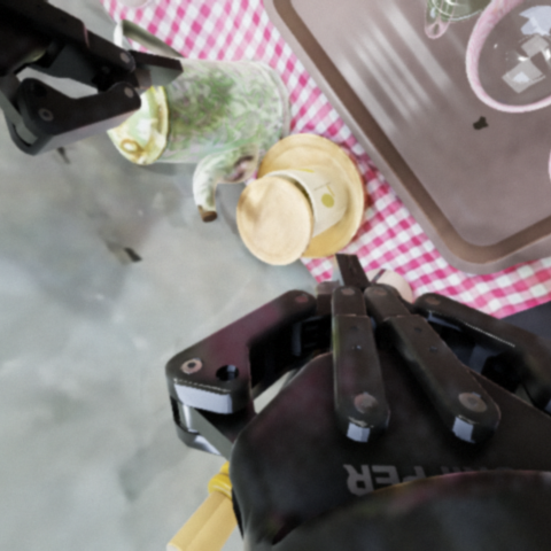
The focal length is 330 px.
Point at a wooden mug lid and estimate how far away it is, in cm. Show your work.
Position in the image: (268, 200)
Endpoints: (274, 176), (274, 265)
Size in pixels = 265 - 176 = 89 px
True size ≈ 9.8 cm
Distance = focal length × true size / size in pixels = 330 × 9.8 / 89 = 36.3 cm
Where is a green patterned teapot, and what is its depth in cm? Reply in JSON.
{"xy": [246, 110], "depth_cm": 36.7}
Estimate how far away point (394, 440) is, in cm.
7.3
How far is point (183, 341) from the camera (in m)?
0.315
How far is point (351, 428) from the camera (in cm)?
7.1
